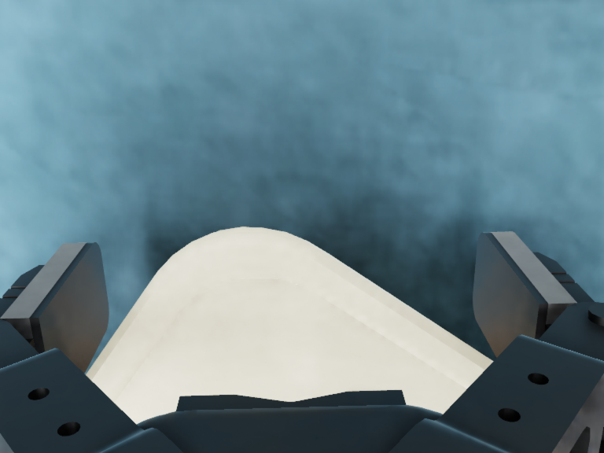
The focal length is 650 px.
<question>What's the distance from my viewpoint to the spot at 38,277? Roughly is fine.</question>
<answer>12 centimeters.</answer>
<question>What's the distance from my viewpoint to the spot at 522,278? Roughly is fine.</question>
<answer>12 centimeters.</answer>
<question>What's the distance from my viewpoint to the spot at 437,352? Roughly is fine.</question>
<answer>13 centimeters.</answer>
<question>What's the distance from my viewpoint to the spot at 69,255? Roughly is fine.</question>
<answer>13 centimeters.</answer>
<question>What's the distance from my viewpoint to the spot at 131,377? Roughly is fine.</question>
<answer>13 centimeters.</answer>
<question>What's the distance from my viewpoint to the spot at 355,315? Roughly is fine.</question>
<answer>12 centimeters.</answer>
